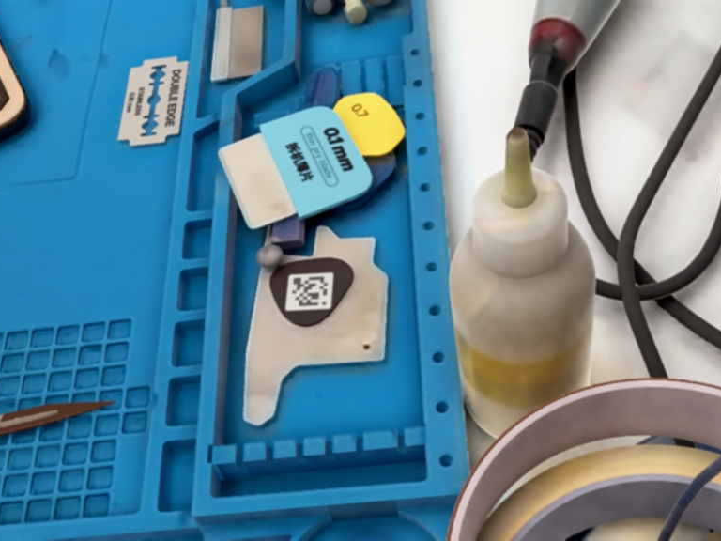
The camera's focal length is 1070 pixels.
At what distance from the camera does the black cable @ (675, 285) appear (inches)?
11.5 inches.
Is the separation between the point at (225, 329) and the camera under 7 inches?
No.
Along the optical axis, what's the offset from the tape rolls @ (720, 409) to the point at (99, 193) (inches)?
4.9 inches.
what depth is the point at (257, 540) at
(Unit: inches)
10.5 inches.
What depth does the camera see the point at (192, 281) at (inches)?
12.7 inches.
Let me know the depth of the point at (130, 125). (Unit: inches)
14.4 inches.
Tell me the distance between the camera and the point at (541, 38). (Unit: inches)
13.2 inches.
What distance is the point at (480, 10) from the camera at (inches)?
15.1 inches.
